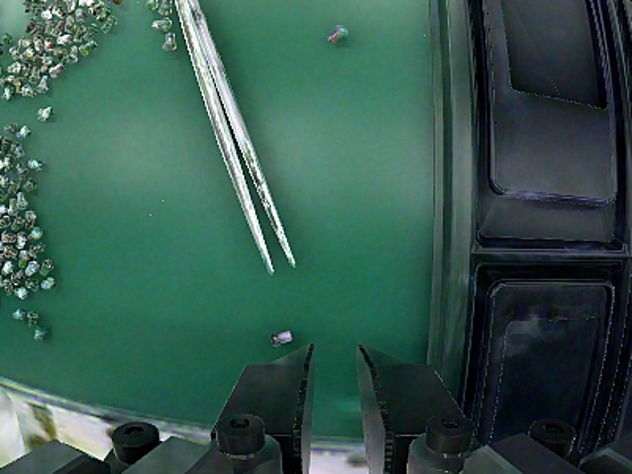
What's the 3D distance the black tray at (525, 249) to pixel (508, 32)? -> 7.9 centimetres
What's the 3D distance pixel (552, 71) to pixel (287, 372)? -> 13.6 centimetres
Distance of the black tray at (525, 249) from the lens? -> 11.8 centimetres
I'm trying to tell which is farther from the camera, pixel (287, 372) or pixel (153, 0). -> pixel (153, 0)
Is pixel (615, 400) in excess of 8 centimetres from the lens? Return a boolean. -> true
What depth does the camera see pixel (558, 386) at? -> 12.5 centimetres
